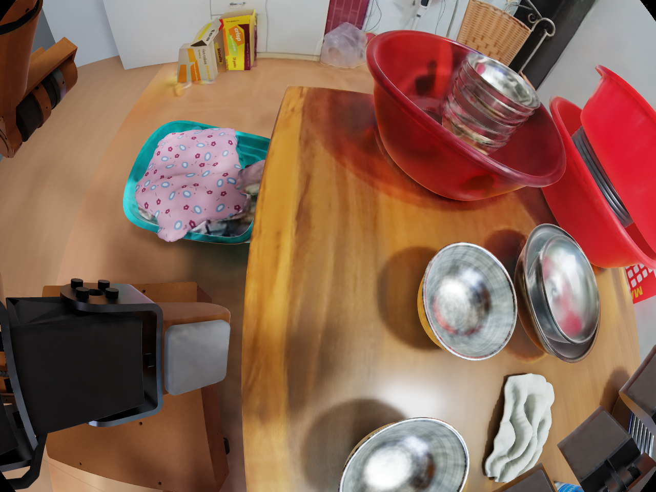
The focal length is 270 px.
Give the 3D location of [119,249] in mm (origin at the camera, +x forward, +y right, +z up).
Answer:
(963, -916, -15)

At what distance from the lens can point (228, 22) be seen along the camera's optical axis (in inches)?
47.57

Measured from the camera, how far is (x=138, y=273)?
0.940m

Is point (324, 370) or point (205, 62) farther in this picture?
point (205, 62)

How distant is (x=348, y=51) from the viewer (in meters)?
1.495

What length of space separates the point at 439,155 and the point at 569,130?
1.612ft

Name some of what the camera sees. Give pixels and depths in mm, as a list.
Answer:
- inner nested steel bowl (555,304): 290 mm
- snack box (218,38): 1283 mm
- pink cloth (185,189): 656 mm

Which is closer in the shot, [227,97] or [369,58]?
[369,58]

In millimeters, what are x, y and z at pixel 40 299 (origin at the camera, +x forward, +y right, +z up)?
(41, -73, -14)

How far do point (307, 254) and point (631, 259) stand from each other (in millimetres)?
536

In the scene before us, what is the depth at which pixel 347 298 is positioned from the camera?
27.3cm

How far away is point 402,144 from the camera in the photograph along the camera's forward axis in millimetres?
300

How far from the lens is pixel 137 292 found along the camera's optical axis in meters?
0.064

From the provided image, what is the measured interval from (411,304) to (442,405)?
0.384ft

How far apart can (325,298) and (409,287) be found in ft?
0.306

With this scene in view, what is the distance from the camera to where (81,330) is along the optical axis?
0.041m

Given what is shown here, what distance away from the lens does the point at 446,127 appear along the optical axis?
36.1 cm
